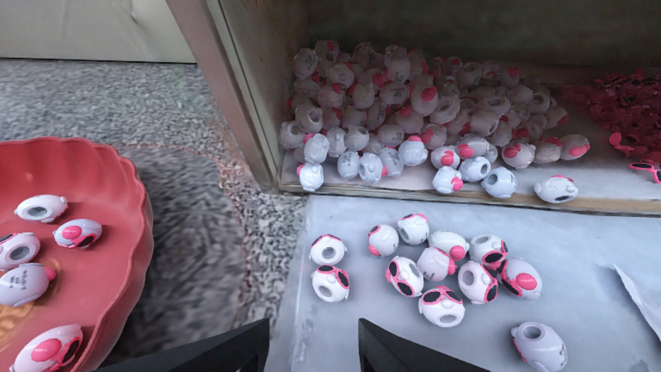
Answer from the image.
Give me the range from the camera to the spot at pixel 423,229. I need it in centimeters. -> Roughly 15.6 centimetres
How far is the spot at pixel 423,229 located from the spot at pixel 230,186 (centimeters)? -> Roughly 18.4 centimetres
What distance separates the spot at pixel 151,79 from the camera (centimeters)? -> Roughly 32.5 centimetres
Is it the case that the spot at pixel 230,186 is closer to the camera than the spot at pixel 288,282? (Y/N) -> N
The spot at pixel 529,123 is how far from the camera (centimeters)? -> Roughly 21.2 centimetres
